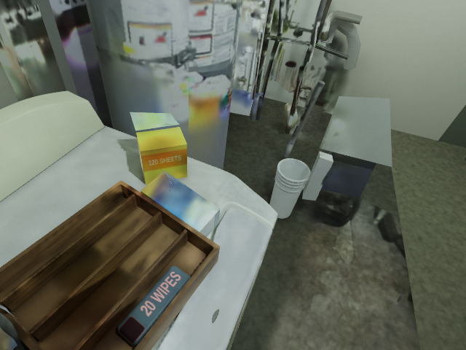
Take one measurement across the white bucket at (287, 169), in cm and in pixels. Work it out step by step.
True size ≈ 16.1 cm
Opposite edges: (274, 184), (300, 192)
Size in pixels = sqrt((300 - 274)^2 + (192 - 184)^2) = 27 px
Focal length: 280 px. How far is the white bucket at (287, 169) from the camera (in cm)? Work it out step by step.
Distance from the camera = focal length * true size / size in pixels = 280 * 16.1 / 27 = 167.0 cm
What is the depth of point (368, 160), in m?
1.444
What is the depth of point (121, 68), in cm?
103.3
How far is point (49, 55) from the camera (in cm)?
102.7
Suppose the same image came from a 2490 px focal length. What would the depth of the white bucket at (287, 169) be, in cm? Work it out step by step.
Distance from the camera = focal length * true size / size in pixels = 2490 * 16.1 / 27 = 1484.8 cm
